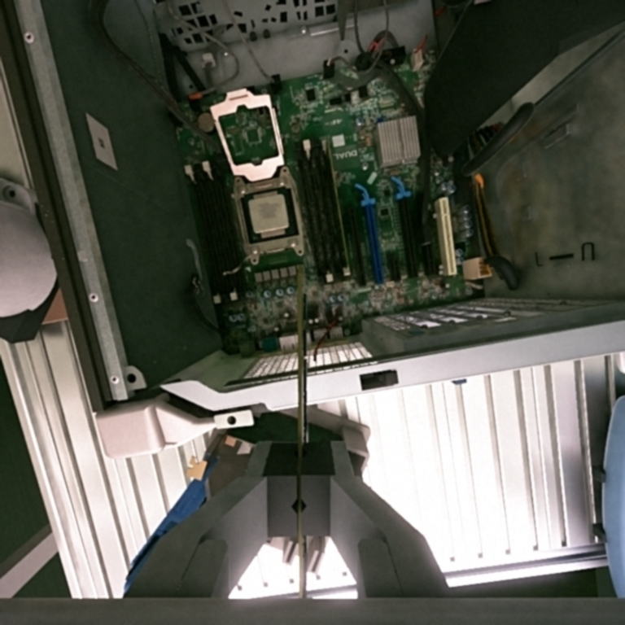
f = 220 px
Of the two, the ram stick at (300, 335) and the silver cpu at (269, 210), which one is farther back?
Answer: silver cpu
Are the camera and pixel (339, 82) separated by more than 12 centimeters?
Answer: yes
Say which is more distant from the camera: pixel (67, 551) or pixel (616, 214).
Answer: pixel (67, 551)
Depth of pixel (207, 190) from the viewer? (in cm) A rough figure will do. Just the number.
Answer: 26
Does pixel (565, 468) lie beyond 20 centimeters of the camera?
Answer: yes
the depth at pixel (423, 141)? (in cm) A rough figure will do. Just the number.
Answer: 24
